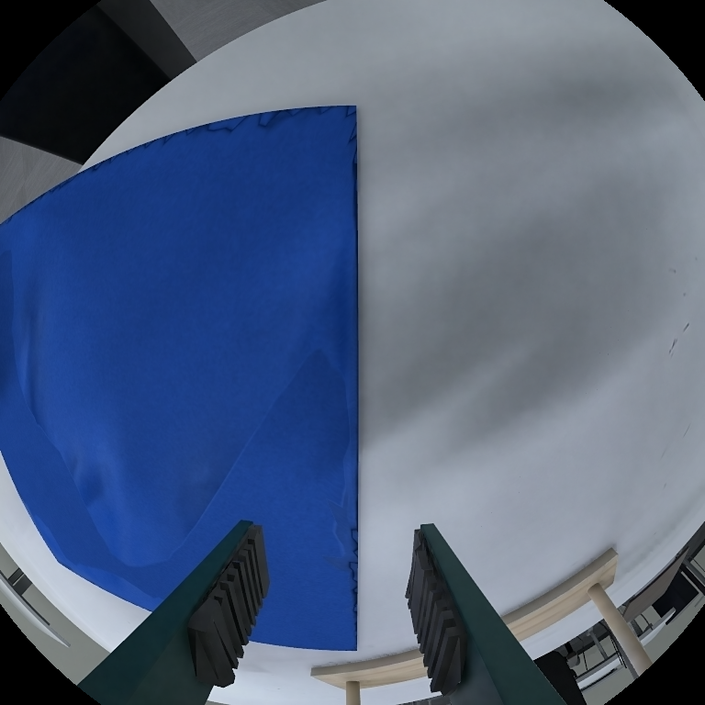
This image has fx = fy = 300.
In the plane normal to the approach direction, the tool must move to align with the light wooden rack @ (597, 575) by 23 cm right and 14 cm down.
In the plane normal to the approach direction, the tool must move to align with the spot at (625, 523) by 25 cm right and 9 cm down.
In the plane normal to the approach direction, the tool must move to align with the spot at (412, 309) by 3 cm right and 8 cm up.
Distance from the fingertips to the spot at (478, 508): 11 cm.
